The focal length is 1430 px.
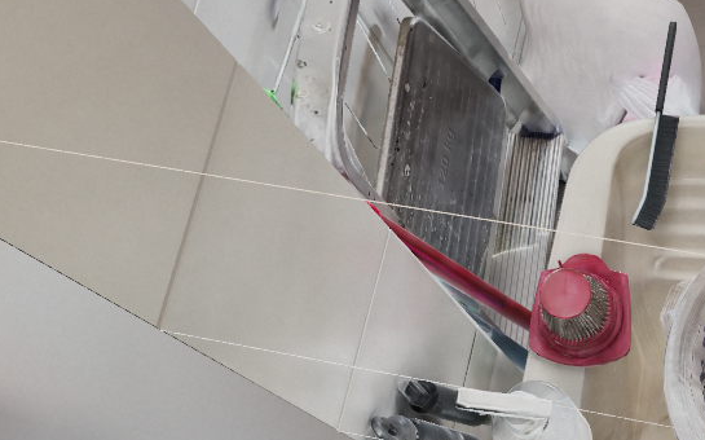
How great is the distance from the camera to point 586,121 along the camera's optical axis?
6.623 feet

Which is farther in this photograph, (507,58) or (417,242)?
(507,58)

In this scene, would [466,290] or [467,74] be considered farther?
[467,74]

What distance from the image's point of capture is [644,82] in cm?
200.2

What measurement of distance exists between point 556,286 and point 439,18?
1.382ft

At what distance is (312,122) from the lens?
1.273 metres

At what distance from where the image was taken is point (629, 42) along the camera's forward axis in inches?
79.77

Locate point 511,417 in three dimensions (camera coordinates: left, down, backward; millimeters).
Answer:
(-135, 167, -1210)

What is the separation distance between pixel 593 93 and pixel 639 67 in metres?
0.076

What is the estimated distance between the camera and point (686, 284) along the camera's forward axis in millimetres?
1227

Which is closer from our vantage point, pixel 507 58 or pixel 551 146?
pixel 507 58

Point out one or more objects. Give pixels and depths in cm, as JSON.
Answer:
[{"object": "red vacuum filter", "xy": [580, 289], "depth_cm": 131.5}]

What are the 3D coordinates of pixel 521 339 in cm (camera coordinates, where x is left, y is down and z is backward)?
(-22.7, 16.1, -191.3)

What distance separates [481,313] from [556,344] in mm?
271

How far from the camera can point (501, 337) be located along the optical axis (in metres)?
1.631

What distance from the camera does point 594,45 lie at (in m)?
2.038

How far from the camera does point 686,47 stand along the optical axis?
204.6cm

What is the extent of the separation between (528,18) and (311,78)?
0.922m
